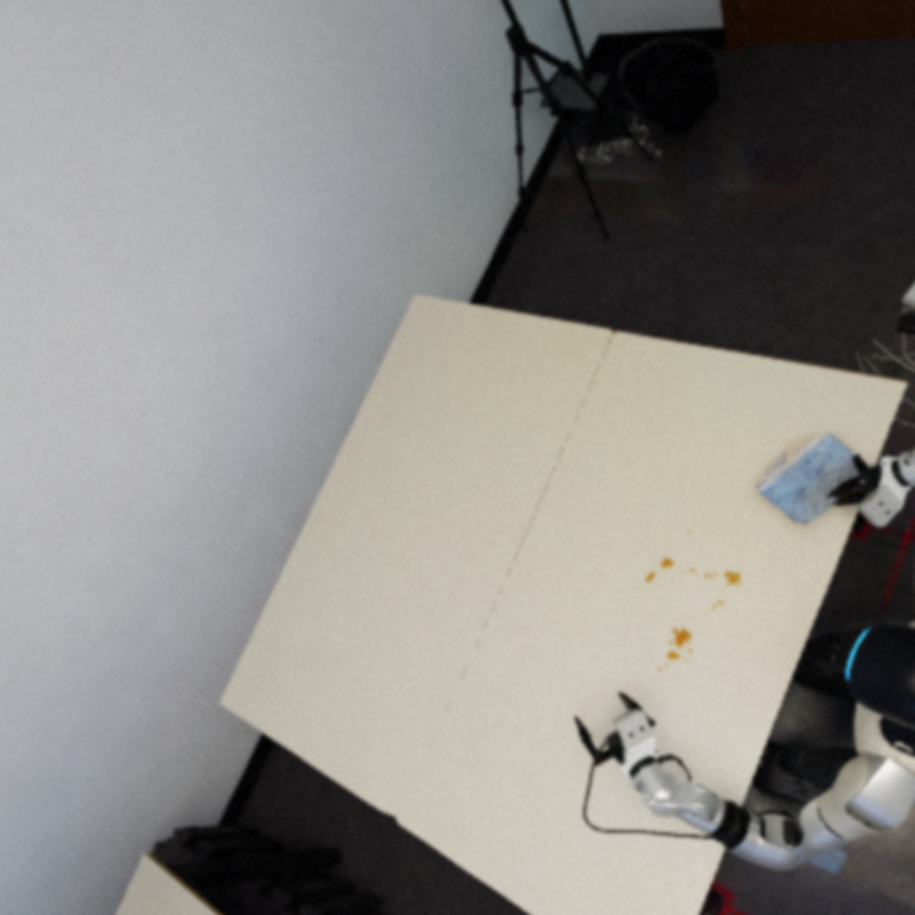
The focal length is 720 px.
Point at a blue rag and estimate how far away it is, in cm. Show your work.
Position in the image: (816, 468)
Opposite edges: (777, 509), (843, 443)
Span in pixels = √((843 - 777)² + (509 - 443)²) = 93 px
True span ≈ 17.2 cm
Distance from the camera = focal length · true span / span in pixels = 720 · 17.2 / 93 = 133.2 cm
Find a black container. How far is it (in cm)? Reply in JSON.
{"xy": [675, 119], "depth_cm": 265.2}
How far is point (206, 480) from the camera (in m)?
2.045
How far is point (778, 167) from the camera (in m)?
2.491
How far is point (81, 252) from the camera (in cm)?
158.7
